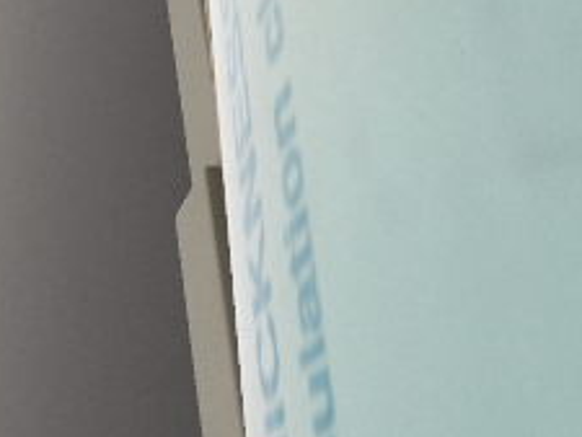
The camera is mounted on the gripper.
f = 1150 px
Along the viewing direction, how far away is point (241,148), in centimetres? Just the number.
7.9
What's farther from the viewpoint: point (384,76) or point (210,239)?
point (210,239)
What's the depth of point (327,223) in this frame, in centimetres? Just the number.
6.1
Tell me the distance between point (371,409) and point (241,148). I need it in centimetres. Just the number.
2.8
